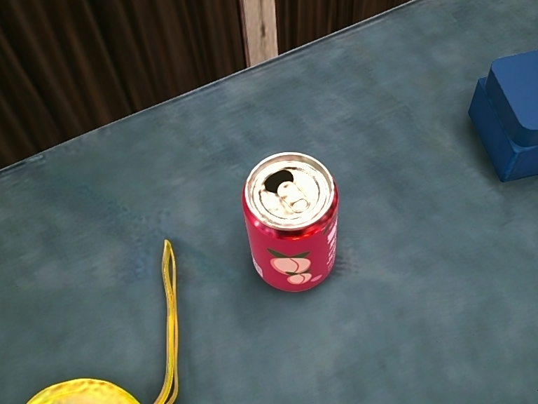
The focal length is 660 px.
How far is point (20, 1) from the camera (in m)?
0.728
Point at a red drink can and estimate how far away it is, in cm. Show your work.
Pixel: (305, 207)
Edge pixels: (246, 222), (336, 222)
Span in the image = 336 − 246 = 90 px
Real span ≈ 5.0 cm
Distance from the camera = focal length × real span ÷ span in the image = 660 × 5.0 ÷ 90 = 36.7 cm
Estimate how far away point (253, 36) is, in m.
0.930
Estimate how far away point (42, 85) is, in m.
0.831
